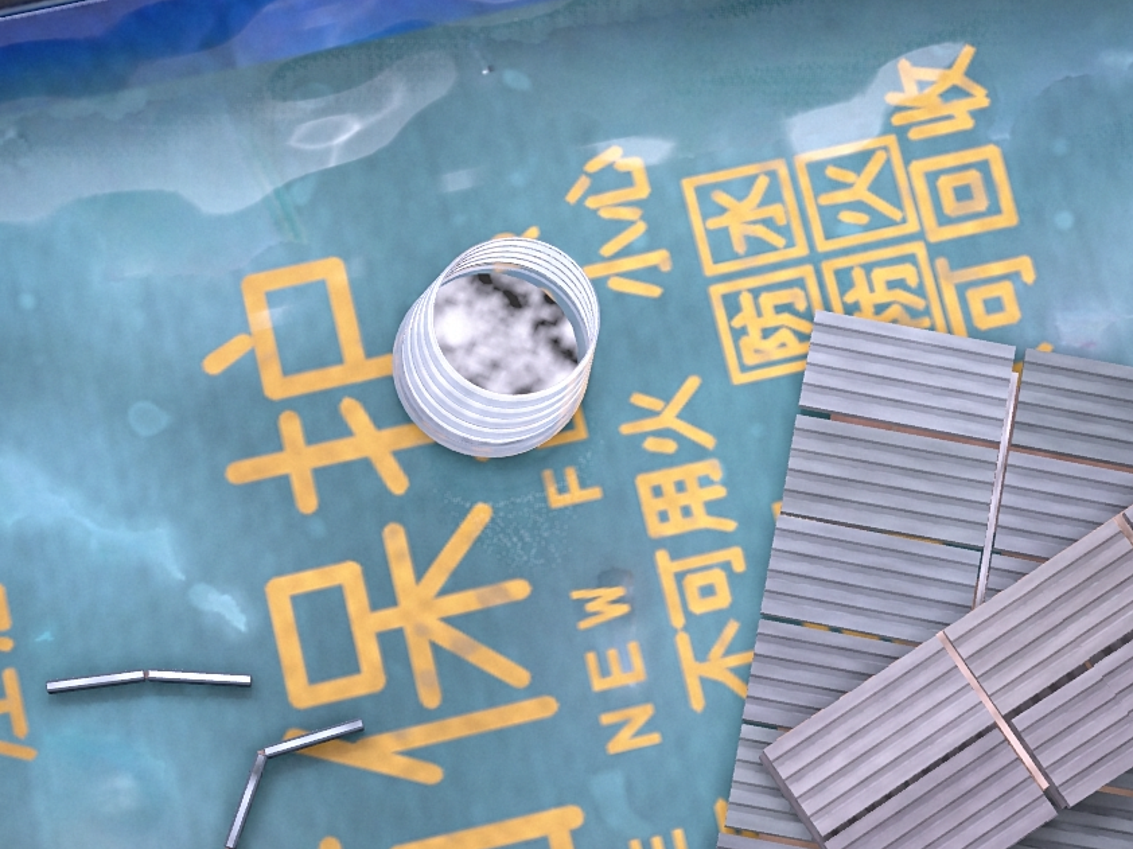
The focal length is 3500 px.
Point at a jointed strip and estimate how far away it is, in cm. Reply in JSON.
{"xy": [121, 676], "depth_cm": 156.2}
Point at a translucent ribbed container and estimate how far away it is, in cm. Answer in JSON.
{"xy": [472, 362], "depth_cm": 160.0}
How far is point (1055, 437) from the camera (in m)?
1.610
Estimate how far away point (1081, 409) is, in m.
1.614
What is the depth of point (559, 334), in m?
1.606
